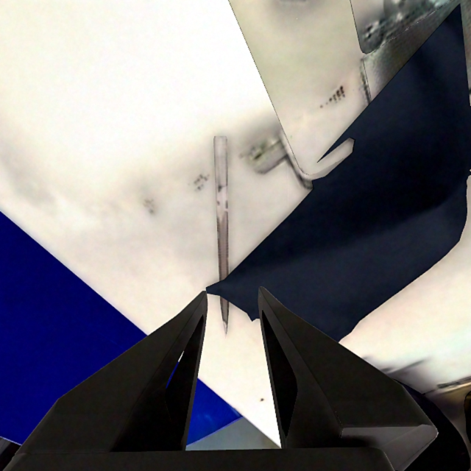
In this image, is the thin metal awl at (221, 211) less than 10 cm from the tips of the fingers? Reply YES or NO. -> YES
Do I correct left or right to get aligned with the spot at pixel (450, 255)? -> right
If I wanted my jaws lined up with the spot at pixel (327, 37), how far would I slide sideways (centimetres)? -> 6.7 to the right
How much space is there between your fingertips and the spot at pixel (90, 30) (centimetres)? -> 20.9
